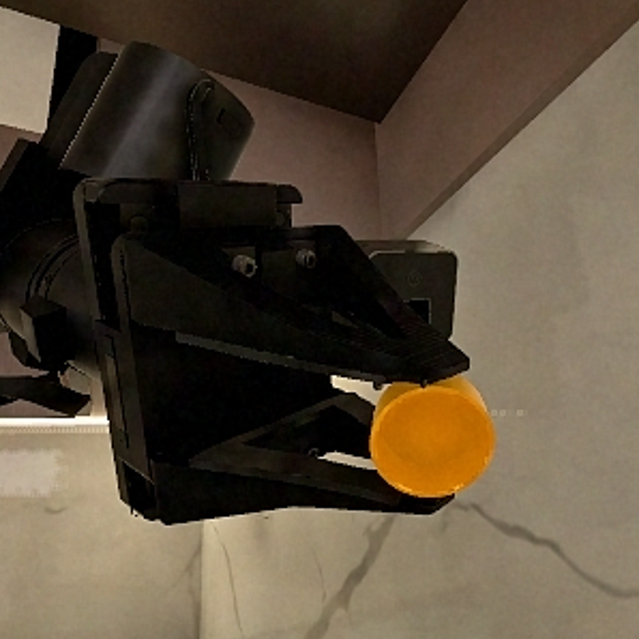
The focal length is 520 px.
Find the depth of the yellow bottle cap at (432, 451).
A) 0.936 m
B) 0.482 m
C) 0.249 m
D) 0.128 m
D)

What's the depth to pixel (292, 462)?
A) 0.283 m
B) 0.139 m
B)

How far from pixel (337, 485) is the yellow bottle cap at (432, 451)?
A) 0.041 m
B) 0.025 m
B)

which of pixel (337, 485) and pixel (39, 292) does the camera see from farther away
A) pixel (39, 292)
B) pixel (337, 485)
A)

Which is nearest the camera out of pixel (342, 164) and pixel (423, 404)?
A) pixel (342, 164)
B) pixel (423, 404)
B)

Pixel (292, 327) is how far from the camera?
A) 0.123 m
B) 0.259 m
A)

